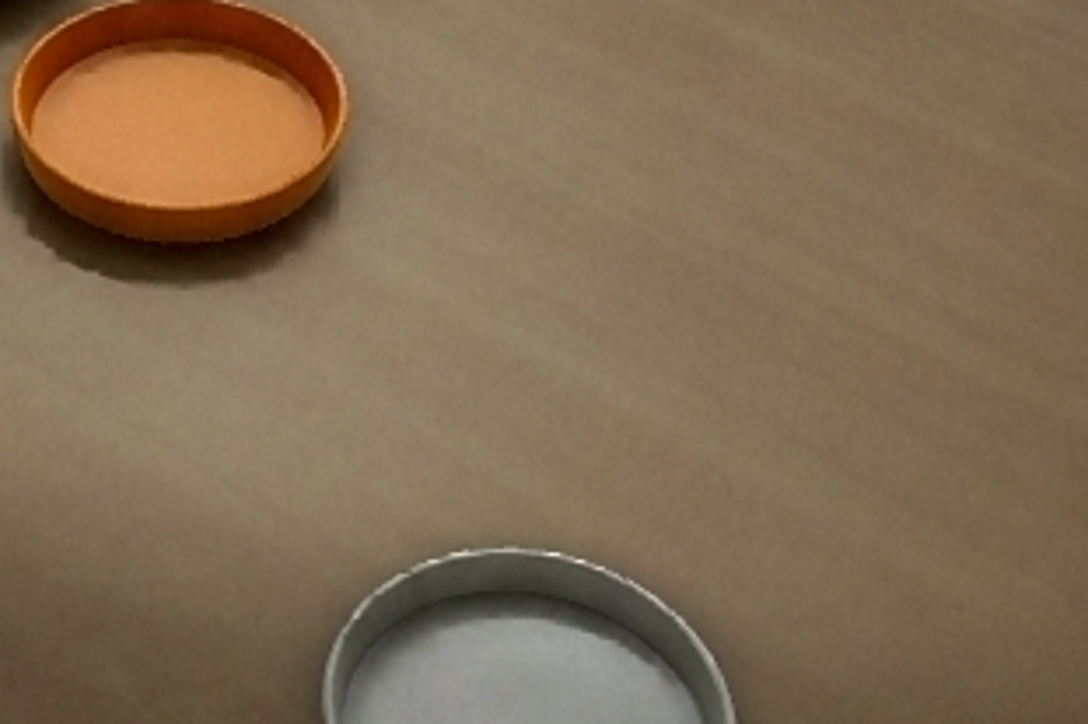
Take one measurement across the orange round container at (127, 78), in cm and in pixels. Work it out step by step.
Actual span: about 8.7 cm
Edges: (13, 118), (346, 118)
Span in pixels = 346 - 13 = 333 px
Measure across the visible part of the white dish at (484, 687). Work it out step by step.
Actual span: about 8.5 cm
Edges: (321, 708), (733, 708)
Span in pixels = 733 - 321 = 412 px
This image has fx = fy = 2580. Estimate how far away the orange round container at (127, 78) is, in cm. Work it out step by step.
Depth = focal length * actual span / span in pixels = 2580 * 8.7 / 333 = 67.4 cm
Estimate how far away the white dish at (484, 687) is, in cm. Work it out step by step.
Depth = focal length * actual span / span in pixels = 2580 * 8.5 / 412 = 53.2 cm
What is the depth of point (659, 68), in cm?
72.0
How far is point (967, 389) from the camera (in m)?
0.62
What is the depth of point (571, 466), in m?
0.60
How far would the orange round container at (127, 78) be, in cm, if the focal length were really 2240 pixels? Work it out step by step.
Depth = focal length * actual span / span in pixels = 2240 * 8.7 / 333 = 58.5 cm
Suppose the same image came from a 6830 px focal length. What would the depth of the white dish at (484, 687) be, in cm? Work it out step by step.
Depth = focal length * actual span / span in pixels = 6830 * 8.5 / 412 = 140.9 cm
